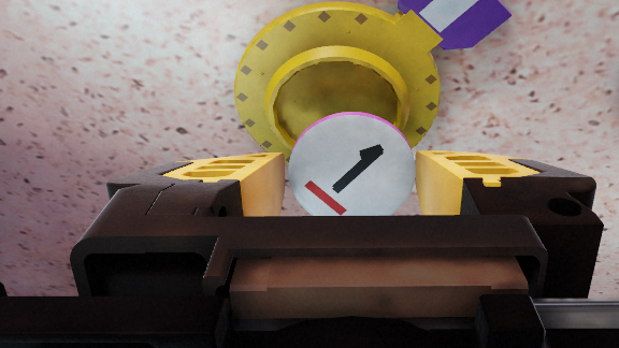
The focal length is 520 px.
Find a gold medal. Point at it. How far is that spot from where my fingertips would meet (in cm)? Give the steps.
Where the fingertips would meet: at (352, 167), depth: about 16.7 cm
Gold medal: at (313, 52), depth: about 16.4 cm
Ahead = object depth - fingertip depth = 16.4 - 16.7 = -0.3 cm
Right of the fingertips: about -1.2 cm
Down from the fingertips: about -3.7 cm
Straight-line distance = sqrt(ahead^2 + right^2 + down^2) = sqrt((-0.3)^2 + (-1.2)^2 + (-3.7)^2) = 3.9 cm
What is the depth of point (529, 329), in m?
0.063
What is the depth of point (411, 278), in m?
0.070
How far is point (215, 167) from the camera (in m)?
0.129
